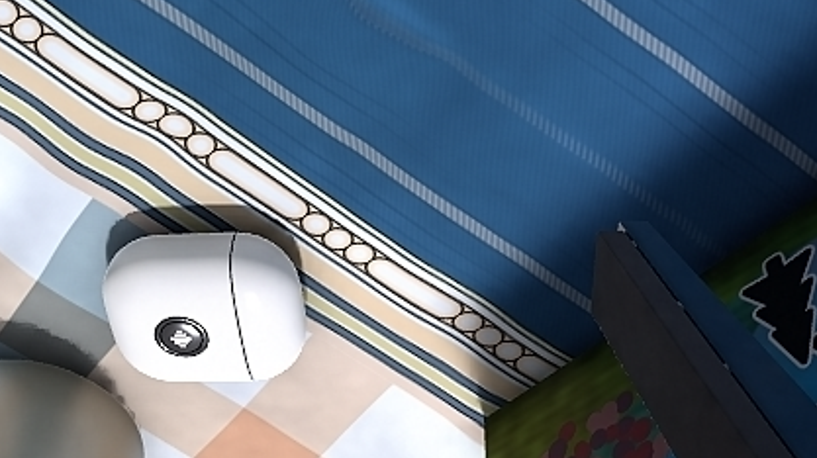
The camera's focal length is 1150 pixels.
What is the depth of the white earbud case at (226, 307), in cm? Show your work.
Actual size: about 5.4 cm
Endpoints: (105, 307), (303, 307)
Size in the image = 303 - 105 = 198 px
Distance from the camera = focal length * actual size / size in the image = 1150 * 5.4 / 198 = 31.4 cm
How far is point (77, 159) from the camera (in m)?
0.309
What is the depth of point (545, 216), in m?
0.302
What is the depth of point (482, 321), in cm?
32.4
